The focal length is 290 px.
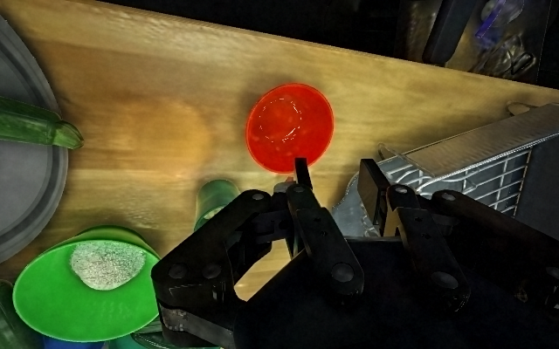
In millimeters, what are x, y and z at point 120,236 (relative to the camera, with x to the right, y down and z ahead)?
(-179, 71, 330)

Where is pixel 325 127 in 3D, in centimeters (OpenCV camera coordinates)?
(5.7, -5.8, 36.4)

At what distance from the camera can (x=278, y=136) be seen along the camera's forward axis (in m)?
0.392

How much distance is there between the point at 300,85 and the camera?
1.045ft

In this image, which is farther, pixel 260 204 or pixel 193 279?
pixel 260 204

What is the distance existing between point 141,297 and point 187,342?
37.0 centimetres

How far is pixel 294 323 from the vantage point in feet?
0.229

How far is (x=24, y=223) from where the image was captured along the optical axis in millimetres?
339

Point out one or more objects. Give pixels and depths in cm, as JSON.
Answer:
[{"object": "green bowl", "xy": [53, 312], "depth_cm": 35.5}, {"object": "zucchini", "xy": [42, 128], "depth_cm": 27.3}, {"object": "red bowl", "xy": [310, 125], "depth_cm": 38.3}]

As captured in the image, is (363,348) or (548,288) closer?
(363,348)

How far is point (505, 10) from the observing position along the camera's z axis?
1.939ft

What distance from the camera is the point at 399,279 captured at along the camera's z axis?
0.081 meters

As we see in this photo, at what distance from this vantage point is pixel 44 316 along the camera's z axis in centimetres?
34.5

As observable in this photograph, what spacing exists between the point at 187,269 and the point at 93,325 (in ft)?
1.308

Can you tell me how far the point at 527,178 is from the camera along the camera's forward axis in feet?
1.667

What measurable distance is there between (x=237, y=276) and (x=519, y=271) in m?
0.095

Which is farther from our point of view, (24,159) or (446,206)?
(24,159)

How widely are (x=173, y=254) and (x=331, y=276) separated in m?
0.049
